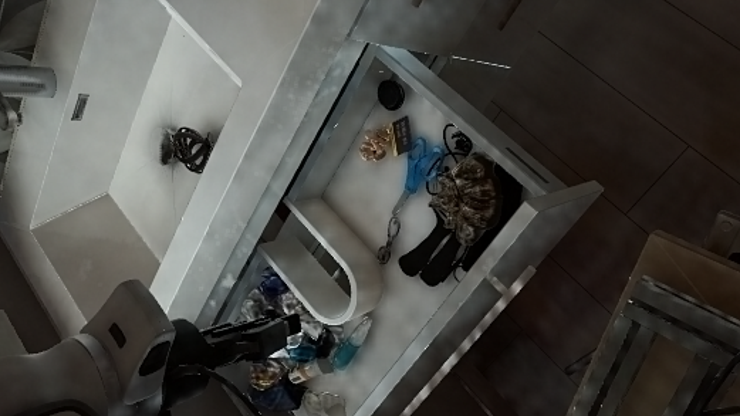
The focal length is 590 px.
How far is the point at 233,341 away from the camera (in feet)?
1.828

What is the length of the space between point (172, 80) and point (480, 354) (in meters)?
1.039

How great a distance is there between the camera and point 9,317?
1063 mm

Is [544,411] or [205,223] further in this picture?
[544,411]

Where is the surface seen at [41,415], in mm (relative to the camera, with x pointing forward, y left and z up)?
(402, 217, -138)

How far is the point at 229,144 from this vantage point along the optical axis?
0.745 meters

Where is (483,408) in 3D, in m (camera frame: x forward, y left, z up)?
(1.489, -0.288, -0.506)

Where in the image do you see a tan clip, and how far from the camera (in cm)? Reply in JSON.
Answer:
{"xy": [370, 151], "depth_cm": 88.6}

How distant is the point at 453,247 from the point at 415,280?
0.093 m

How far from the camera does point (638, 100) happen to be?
1262 mm

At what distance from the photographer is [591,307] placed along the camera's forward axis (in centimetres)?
137.5

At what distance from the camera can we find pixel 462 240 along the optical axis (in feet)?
2.614

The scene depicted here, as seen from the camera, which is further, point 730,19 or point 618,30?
point 618,30

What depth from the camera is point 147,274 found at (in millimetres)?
1076

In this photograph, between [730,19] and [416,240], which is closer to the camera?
[416,240]

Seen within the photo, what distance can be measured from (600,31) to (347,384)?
92.3 cm

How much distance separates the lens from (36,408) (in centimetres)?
41.2

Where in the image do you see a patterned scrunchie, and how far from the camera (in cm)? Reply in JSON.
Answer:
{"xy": [468, 189], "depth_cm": 77.1}

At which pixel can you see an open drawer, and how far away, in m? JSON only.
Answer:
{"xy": [378, 391], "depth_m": 0.741}

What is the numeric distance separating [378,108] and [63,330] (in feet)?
2.264
